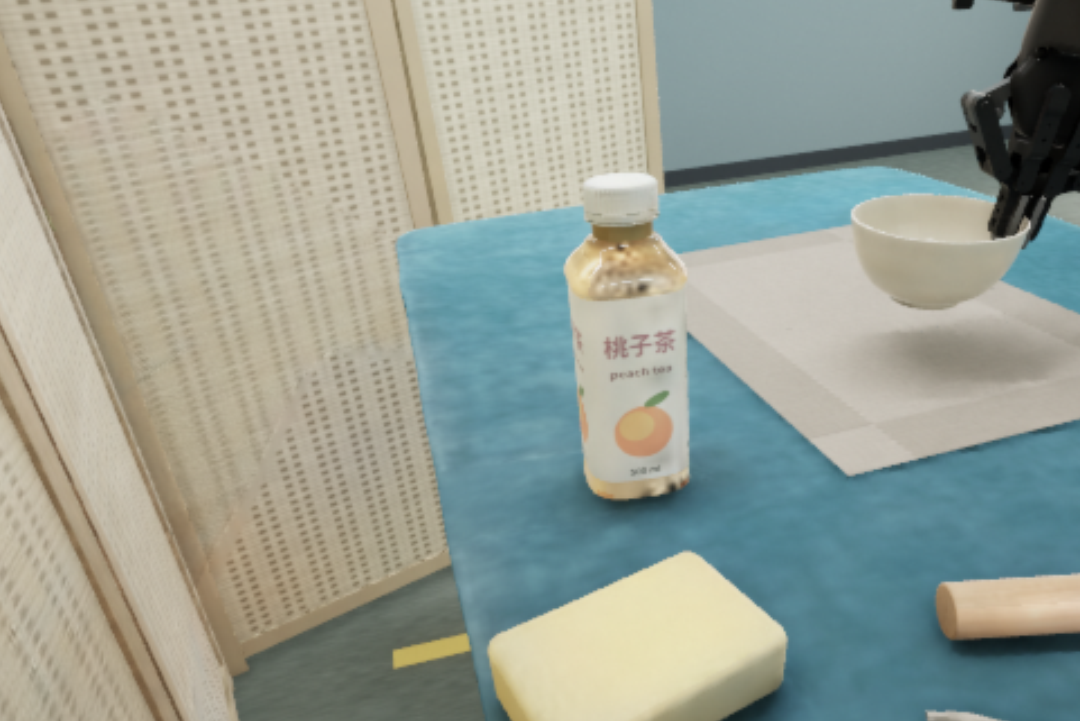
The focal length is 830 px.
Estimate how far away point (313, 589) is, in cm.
142.8
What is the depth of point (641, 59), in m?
1.456
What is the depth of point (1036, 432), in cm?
52.4
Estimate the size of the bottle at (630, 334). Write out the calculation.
True size ≈ 15.6 cm
Edge pixels: (622, 226), (642, 496)
Size in the image = √((642 − 622)² + (496 − 226)²) = 271 px
